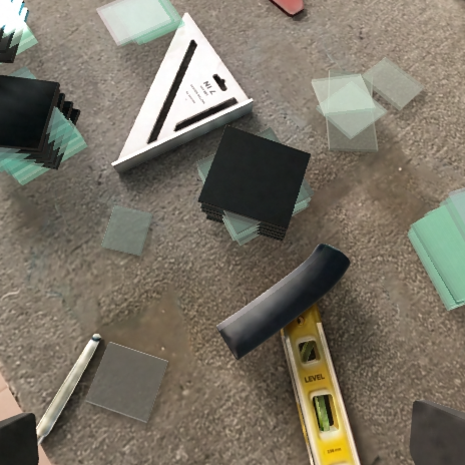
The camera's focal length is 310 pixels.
[request] In the wrist camera's image, what's the vertical gap between the point at [221, 131] and the gripper's pointing direction in cm? A rough figure will do. Say it as you would aloud.
[reply] Fourteen centimetres up.
[request] What is the forward (approach-axis) distance from the jaw tips to the point at [221, 131] in cm? A rough figure will do. Say it as you would aloud.
[reply] Thirty-six centimetres.
[request] The black curved cylinder seen at [293, 293]: still ahead of the fingertips after they advance 11 centimetres in the direction they face? True or false?
[reply] True.
[request] How far would the fingers have to move in a straight line to touch the point at [172, 363] in cm? A rough figure will do. Say it as you would aloud.
[reply] Twenty-eight centimetres.
[request] My fingers vs the black curved cylinder seen at [293, 293]: how far apart, left to right in cm? A rough figure will do. Say it as you would aloud.
[reply] Seven centimetres right.
